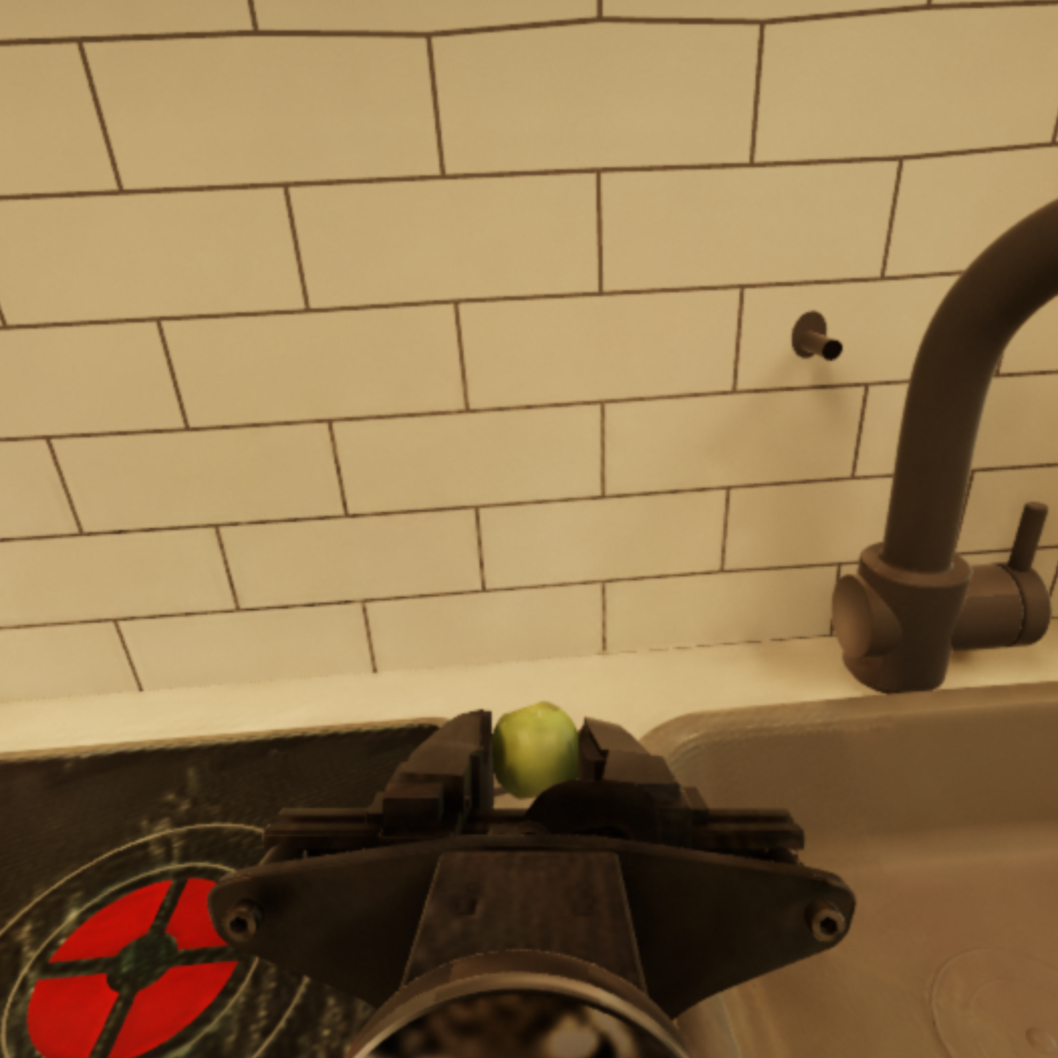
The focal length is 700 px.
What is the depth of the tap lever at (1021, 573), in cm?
26.8
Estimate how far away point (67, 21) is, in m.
0.195
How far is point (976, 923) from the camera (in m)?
0.252
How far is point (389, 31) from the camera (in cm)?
20.1
